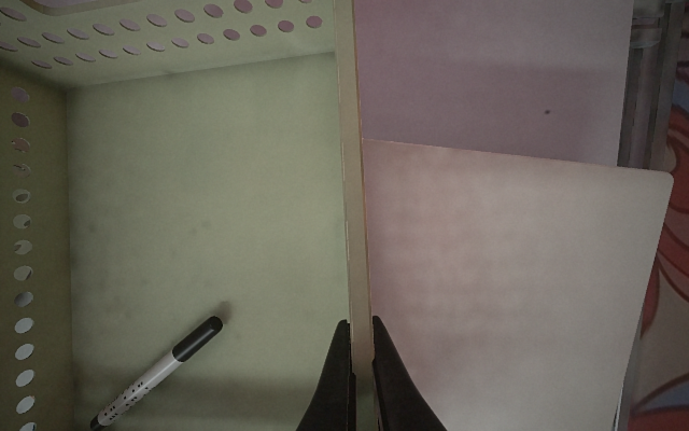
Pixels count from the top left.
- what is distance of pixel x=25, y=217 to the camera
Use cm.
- 24.6 centimetres from the camera.
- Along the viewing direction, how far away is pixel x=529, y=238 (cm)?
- I'd say 15.7 centimetres.
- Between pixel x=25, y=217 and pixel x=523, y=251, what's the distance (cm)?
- Just about 39.3 centimetres.
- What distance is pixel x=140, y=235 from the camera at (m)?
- About 0.175 metres from the camera.
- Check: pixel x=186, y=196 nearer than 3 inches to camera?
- nope
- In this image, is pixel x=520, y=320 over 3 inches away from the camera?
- yep
